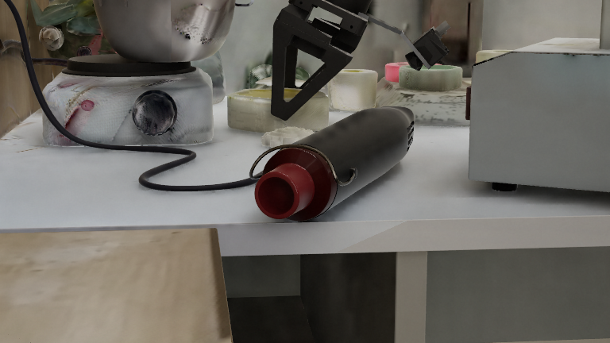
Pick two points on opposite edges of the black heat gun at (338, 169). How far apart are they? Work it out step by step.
True size ~ 4.2 cm
Opposite edges: (322, 129), (350, 195)
Apparent size = sqrt((350 - 322)**2 + (195 - 129)**2) = 72 px
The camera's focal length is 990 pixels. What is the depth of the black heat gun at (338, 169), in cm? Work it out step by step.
Distance = focal length * true size / apparent size = 990 * 4.2 / 72 = 57.8 cm
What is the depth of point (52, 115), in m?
0.731
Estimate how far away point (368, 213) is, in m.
0.552
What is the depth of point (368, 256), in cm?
64.1
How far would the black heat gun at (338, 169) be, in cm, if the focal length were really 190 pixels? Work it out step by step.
Distance = focal length * true size / apparent size = 190 * 4.2 / 72 = 11.1 cm
